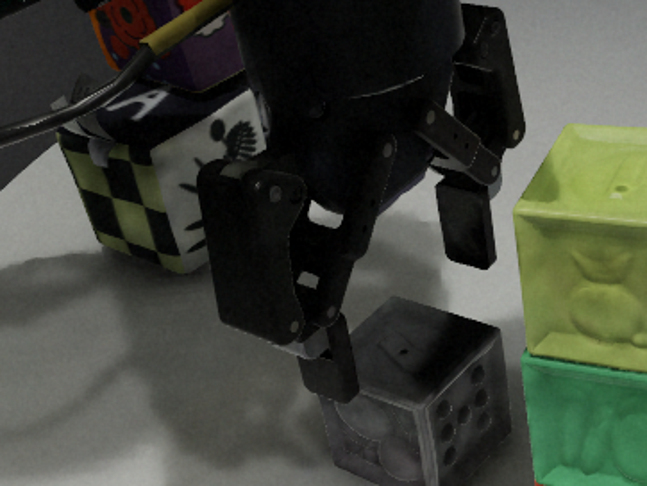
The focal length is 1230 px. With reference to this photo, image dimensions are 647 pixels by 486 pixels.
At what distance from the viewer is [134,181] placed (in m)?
0.62

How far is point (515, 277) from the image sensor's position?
1.952 feet

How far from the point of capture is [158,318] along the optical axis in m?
0.62

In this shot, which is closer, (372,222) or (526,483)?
(372,222)

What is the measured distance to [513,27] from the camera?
0.85 m

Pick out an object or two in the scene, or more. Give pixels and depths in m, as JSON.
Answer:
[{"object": "light green block", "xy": [601, 254], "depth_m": 0.343}, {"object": "grey block", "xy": [433, 401], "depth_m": 0.450}]

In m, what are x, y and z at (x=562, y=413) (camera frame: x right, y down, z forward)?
(0.075, 0.053, 0.380)

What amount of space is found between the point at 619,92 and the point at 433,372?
0.34m

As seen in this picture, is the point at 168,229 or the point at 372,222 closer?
the point at 372,222

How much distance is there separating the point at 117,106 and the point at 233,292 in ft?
0.90

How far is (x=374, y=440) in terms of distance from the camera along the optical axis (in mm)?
476

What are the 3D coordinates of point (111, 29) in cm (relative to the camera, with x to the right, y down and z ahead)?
(-11.0, -11.1, 64.8)

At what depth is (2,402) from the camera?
58.0 cm

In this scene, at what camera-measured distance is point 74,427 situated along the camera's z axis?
55.5 cm

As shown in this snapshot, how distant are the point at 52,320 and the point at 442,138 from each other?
28.1 centimetres

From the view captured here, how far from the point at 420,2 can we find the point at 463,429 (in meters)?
0.18

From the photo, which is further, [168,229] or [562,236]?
[168,229]

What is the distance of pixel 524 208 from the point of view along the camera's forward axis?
34.4 centimetres
